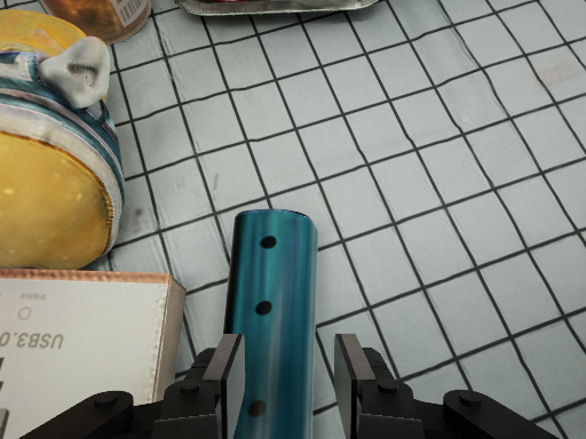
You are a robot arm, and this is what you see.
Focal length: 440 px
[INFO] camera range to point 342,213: 302 mm.
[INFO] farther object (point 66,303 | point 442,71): Point 442,71.
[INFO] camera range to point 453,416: 99 mm.
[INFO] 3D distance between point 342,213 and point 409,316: 80 mm.
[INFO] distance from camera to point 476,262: 288 mm.
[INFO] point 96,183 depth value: 233 mm.
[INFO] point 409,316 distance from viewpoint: 279 mm.
